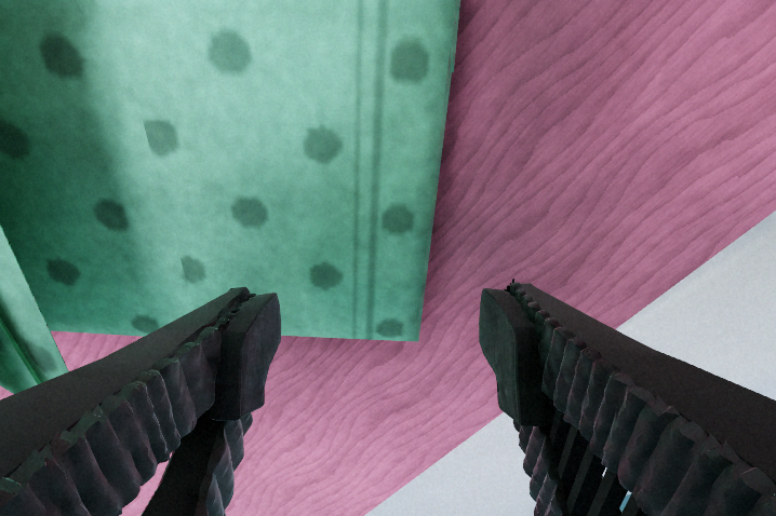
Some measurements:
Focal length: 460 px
What's the lateral misalignment of pixel (88, 132) relative to the jaws? Measure in millimeters. Answer: 64 millimeters to the left
Within 32 millimeters, is the end effector aimed at pixel (109, 18)? Answer: nope
Given the gripper's current pointing direction, how far ahead of the fingertips is pixel (478, 382)? Measure in millimeters. Answer: 40 millimeters
Tell me the sideways offset of pixel (478, 382) relative to the end effector. Measure in millimeters. Answer: 35 millimeters to the right
How far does the TCP still need to travel forward to reach the level of pixel (109, 18)? Measure in millimeters. Answer: 27 millimeters
